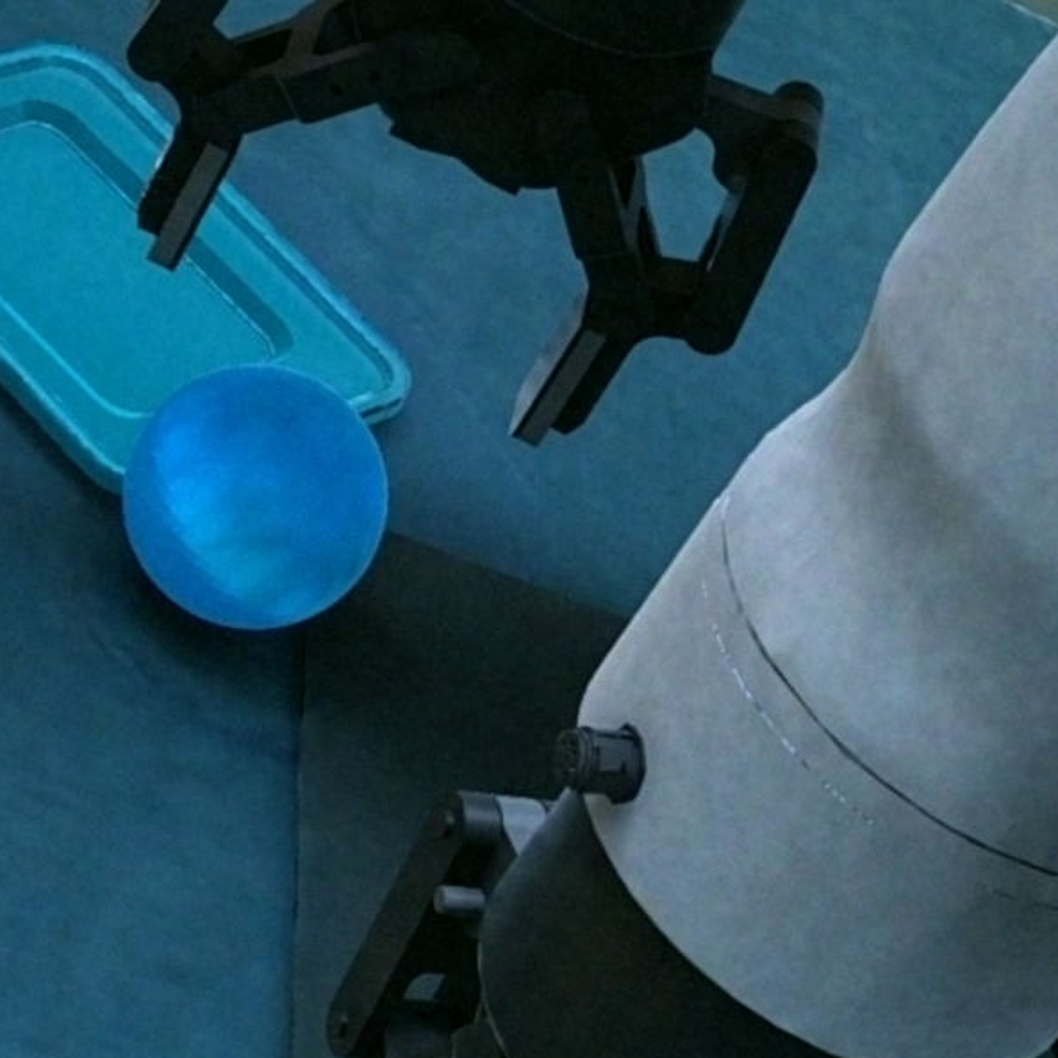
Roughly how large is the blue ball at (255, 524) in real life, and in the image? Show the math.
Actual size ≈ 6.2 cm
Edges: (255, 363), (255, 629)
Size in pixels = 629 − 363 = 266 px
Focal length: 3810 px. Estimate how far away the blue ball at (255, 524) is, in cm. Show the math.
Depth = focal length × actual size ÷ size in pixels = 3810 × 6.2 ÷ 266 = 88.8 cm
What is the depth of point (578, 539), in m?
1.008
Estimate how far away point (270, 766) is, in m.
0.894
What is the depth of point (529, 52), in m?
0.809
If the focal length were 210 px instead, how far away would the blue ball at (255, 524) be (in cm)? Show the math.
Depth = focal length × actual size ÷ size in pixels = 210 × 6.2 ÷ 266 = 4.9 cm
